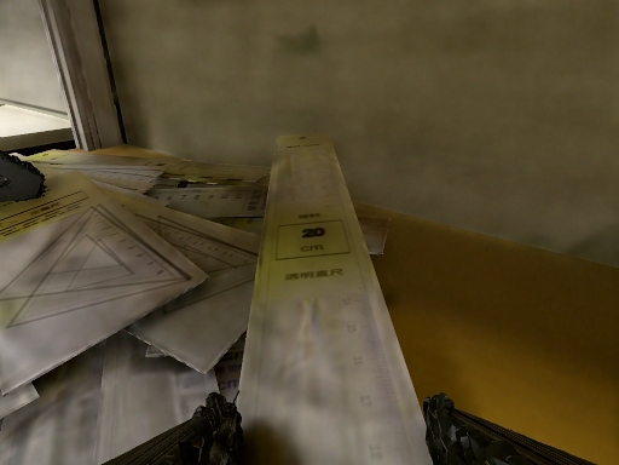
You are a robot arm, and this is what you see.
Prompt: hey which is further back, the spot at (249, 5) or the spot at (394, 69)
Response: The spot at (249, 5) is further away.

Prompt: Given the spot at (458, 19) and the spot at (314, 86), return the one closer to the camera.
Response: The spot at (458, 19).

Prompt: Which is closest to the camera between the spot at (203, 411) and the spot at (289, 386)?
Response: Should be the spot at (203, 411).

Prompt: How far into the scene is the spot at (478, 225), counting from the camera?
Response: The depth is 11 inches.

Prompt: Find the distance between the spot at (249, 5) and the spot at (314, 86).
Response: Around 4 inches.

